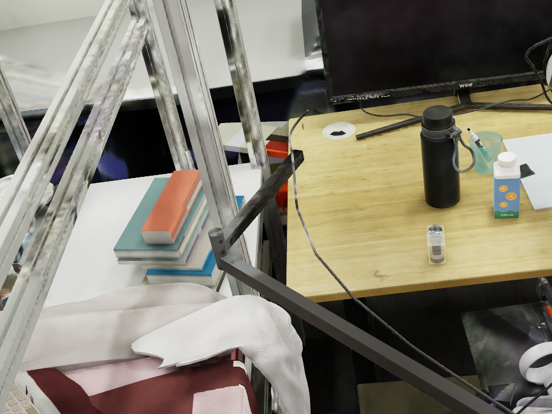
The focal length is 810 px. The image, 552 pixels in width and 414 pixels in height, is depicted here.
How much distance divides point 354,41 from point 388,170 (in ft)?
1.202

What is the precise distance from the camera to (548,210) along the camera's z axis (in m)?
1.781

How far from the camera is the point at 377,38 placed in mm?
2107

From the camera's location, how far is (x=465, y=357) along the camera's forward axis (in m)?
2.464

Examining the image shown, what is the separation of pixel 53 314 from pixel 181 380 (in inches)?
13.11

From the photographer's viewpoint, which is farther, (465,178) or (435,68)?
(435,68)

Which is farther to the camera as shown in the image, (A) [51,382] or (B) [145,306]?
(B) [145,306]

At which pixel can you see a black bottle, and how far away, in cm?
(435, 181), 180.7 cm

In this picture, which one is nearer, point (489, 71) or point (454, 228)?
point (454, 228)

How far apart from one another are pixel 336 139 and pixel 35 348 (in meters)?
1.013

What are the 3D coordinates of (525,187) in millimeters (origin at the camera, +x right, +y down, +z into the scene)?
(575, -46, 1856)

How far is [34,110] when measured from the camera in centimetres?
275.3

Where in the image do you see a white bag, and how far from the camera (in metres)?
[224,326], 1.474 metres

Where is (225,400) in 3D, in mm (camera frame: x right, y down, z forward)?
(-84, 324, 1346)

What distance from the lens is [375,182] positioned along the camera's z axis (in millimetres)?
1980

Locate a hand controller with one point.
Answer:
(532, 355)

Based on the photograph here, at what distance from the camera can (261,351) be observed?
1.434m

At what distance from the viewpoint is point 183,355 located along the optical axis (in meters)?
1.431

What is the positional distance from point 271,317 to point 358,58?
2.903ft

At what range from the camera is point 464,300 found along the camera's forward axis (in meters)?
2.662

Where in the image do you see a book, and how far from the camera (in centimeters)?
[191,247], 185.6 centimeters
